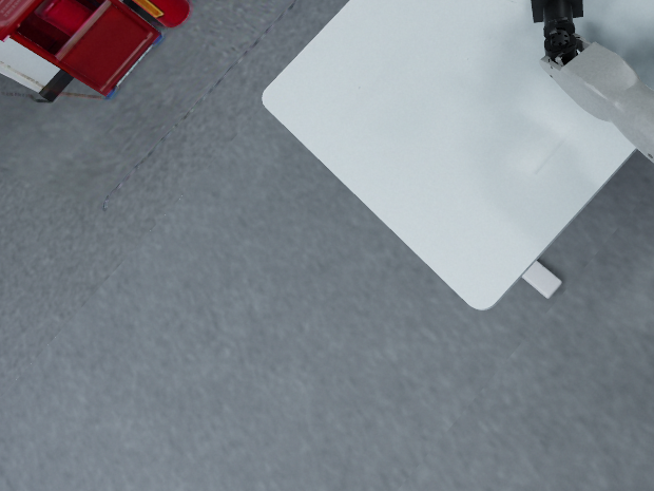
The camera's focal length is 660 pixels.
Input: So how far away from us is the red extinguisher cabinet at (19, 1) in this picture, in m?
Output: around 2.29 metres
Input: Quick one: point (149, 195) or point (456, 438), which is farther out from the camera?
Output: point (149, 195)
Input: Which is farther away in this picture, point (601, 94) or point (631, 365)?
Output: point (631, 365)
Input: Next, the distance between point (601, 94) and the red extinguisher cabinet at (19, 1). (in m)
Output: around 2.04 metres
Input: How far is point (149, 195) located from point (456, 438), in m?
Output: around 1.46 metres
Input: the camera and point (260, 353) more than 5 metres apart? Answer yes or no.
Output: no
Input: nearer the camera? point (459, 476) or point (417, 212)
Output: point (417, 212)
